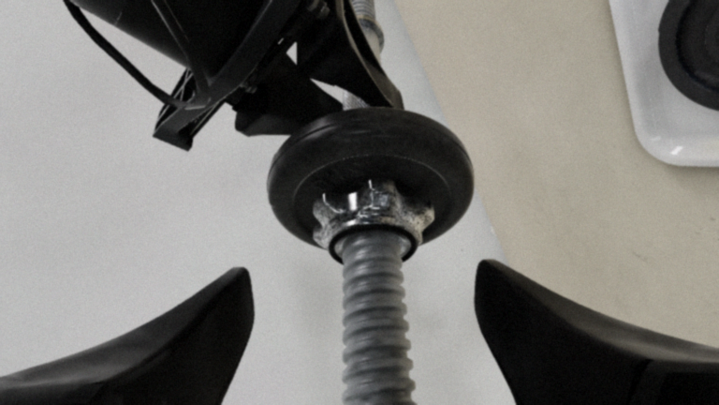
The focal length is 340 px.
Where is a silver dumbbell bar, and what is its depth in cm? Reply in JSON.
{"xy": [379, 321], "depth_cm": 11.5}
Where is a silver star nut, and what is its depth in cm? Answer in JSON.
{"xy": [350, 213], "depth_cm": 13.4}
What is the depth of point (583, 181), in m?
0.37
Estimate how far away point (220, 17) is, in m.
0.12
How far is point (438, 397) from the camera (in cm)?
54.9
